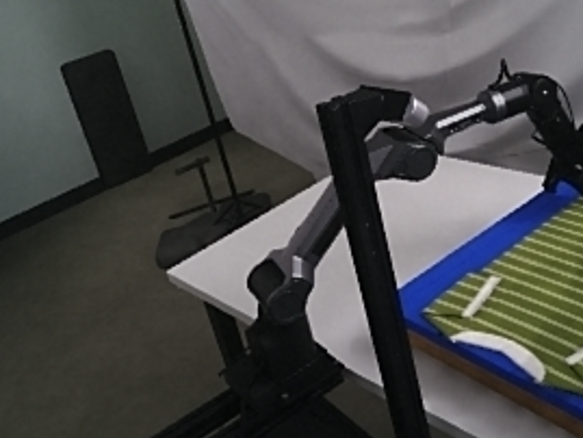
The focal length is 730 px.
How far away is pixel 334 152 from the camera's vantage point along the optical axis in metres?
0.733

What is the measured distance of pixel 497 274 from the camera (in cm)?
114.9

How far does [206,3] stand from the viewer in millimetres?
2601

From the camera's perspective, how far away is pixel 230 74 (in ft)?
8.797

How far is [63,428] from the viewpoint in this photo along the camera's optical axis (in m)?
2.508

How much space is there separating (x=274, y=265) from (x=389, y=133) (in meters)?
0.267

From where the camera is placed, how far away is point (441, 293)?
1.152m

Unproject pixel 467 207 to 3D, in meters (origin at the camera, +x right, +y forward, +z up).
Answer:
(0.376, 1.534, 0.027)

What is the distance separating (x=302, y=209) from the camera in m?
1.725

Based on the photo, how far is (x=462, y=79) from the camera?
198.9cm

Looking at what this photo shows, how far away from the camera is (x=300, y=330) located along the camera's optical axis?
112.2cm

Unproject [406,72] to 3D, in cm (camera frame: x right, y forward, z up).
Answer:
(34.5, 213.0, 43.8)

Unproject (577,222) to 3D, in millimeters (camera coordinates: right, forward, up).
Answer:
(491, 1218, -5)
